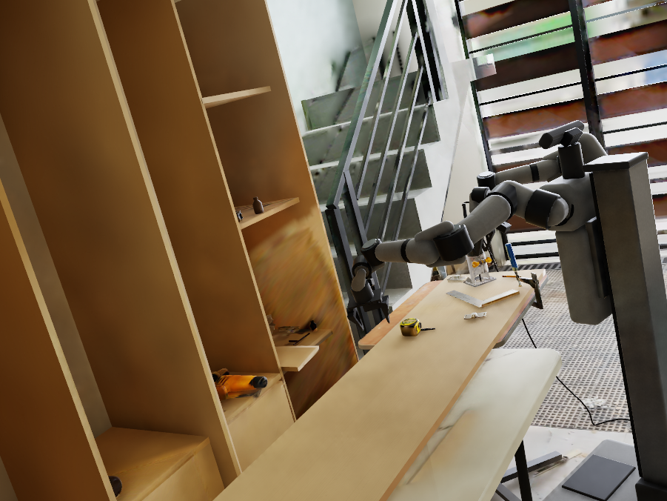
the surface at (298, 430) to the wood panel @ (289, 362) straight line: 0.69 m
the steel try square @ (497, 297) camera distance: 2.18 m
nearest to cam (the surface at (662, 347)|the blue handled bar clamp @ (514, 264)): the surface at (662, 347)
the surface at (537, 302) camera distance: 2.19 m
